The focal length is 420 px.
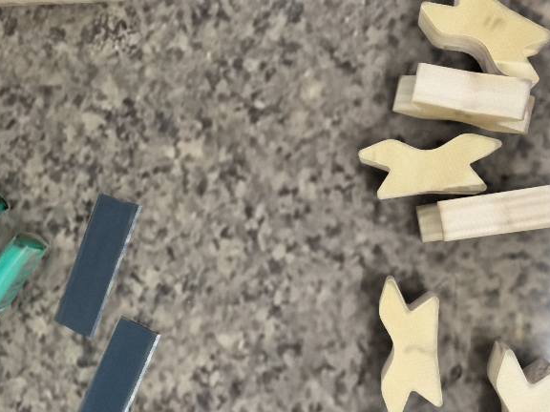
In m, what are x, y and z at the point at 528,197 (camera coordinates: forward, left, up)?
(0.159, -0.101, 0.003)

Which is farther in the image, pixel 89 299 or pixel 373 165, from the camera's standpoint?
pixel 89 299

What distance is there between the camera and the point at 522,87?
0.16m

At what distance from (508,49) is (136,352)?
22.7cm

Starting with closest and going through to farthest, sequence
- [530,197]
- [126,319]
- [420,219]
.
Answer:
[530,197], [420,219], [126,319]

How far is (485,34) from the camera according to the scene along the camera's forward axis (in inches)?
6.80

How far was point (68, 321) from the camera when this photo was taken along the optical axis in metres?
0.23

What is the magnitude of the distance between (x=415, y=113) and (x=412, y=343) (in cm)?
10.2

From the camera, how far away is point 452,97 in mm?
168

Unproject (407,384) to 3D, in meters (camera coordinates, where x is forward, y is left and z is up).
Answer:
(0.174, -0.056, -0.076)

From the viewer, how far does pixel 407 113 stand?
7.56 inches

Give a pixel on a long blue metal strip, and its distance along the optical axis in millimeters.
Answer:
(116,361), 224 millimeters

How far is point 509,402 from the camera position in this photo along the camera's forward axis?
16.3 cm

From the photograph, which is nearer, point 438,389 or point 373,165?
point 438,389

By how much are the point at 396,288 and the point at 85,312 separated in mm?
162

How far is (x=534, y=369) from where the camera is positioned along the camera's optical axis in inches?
6.71

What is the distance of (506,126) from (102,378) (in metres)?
0.23

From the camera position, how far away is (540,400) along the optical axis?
6.31 inches
